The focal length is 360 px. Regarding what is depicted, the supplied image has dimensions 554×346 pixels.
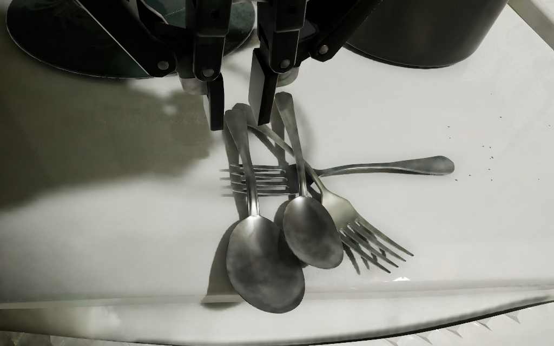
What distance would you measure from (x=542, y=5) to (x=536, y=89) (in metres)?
0.20

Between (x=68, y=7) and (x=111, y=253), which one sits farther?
(x=68, y=7)

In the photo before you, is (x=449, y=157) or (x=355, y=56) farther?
(x=355, y=56)

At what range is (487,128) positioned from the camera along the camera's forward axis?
0.32 metres

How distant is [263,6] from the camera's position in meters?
0.15

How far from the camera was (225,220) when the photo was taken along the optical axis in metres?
0.23

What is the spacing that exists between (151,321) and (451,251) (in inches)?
7.64

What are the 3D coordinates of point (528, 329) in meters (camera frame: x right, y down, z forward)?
(0.161, 0.100, 0.231)

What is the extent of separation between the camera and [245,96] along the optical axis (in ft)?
1.02

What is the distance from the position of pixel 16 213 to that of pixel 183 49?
0.16m

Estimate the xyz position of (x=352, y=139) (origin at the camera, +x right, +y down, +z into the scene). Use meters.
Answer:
(0.061, -0.027, 0.292)

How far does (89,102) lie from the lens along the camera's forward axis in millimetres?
287

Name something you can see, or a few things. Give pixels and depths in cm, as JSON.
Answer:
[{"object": "fork", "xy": [435, 166], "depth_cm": 27.5}, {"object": "spoon", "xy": [264, 288], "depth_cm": 19.4}]

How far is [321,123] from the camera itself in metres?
0.30

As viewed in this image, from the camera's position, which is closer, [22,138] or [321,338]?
[321,338]

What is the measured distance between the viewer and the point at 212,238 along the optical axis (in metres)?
0.22

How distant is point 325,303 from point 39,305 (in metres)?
0.17

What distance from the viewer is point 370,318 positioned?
0.758 ft
